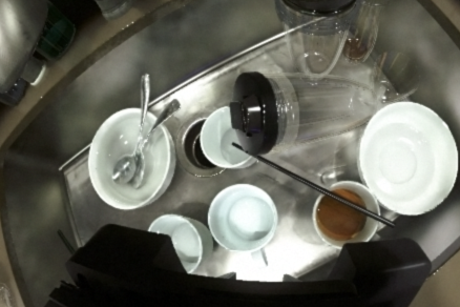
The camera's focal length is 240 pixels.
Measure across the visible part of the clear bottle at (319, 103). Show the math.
Physical size ~ 8.2 cm
Endpoints: (316, 73), (323, 139)
Size in the image = sqrt((323 - 316)**2 + (139 - 73)**2) = 66 px
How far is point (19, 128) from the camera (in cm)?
24.2
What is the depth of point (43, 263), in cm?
24.8
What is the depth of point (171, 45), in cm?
33.3
